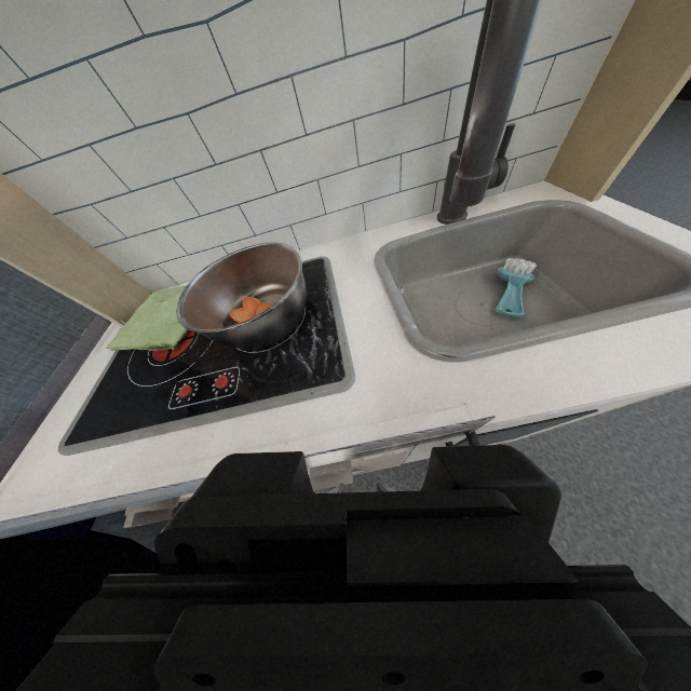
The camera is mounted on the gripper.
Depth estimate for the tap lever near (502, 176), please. 22.7 cm
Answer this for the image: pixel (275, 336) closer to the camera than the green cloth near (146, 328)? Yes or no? yes
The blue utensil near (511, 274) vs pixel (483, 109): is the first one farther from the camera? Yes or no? yes
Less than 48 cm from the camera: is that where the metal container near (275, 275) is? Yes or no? yes
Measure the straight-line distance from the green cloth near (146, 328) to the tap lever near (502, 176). 45.5 cm
